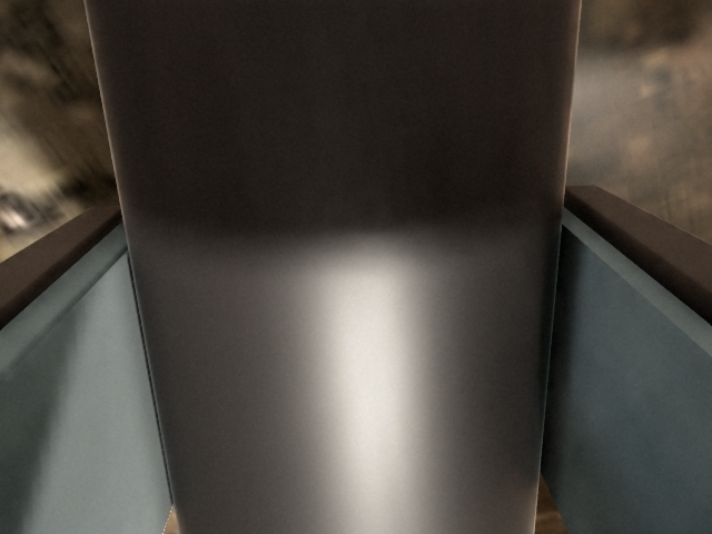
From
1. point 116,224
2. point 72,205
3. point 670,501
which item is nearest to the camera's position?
point 670,501

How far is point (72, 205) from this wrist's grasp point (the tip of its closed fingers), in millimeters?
41

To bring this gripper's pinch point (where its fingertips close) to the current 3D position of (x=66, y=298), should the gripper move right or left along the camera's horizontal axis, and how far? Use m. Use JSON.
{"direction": "left", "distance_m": 0.020}

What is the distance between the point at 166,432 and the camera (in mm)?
61

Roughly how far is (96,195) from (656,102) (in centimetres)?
7.0

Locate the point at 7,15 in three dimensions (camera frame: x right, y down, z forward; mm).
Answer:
(-38, -27, 69)

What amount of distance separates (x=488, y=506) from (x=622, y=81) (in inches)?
1.98

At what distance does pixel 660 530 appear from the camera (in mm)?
42

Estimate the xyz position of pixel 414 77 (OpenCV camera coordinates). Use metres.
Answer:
(0.004, -0.013, 0.045)

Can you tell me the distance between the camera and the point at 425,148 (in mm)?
47

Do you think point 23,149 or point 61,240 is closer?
point 61,240

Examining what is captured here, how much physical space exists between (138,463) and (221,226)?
0.023 meters

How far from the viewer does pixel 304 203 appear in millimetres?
48

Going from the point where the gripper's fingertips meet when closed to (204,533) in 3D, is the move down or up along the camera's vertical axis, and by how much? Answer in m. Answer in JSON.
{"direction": "down", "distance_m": 0.019}

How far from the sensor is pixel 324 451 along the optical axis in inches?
2.21

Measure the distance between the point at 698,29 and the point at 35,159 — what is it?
79 mm

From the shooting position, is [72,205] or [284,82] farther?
[72,205]

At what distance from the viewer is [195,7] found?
0.044 m

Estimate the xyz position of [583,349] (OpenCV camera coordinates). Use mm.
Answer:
(19, 7, 54)

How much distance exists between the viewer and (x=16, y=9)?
0.226 ft

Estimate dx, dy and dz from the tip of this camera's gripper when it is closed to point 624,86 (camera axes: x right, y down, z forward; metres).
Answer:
(0.032, -0.028, 0.004)

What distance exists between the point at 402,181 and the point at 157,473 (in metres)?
0.037

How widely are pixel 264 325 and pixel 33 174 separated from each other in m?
0.046

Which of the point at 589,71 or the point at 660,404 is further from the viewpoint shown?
the point at 589,71

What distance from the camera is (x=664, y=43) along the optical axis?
0.073m

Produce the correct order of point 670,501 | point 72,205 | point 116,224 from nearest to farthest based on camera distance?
1. point 670,501
2. point 116,224
3. point 72,205

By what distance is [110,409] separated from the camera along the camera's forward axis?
5.1cm
